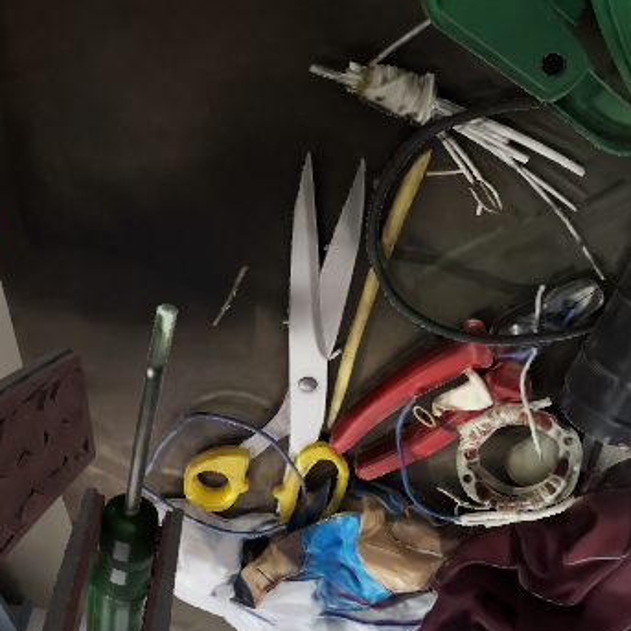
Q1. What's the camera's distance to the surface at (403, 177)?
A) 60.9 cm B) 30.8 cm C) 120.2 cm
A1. B

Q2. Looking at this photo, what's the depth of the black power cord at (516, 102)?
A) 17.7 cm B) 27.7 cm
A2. B

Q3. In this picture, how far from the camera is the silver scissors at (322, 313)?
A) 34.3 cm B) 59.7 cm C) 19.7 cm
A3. A

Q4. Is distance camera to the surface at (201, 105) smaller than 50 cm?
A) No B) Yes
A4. B

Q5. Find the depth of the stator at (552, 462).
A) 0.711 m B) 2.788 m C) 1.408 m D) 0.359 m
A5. D

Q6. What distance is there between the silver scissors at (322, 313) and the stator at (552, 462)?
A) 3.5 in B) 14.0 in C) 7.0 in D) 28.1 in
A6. C

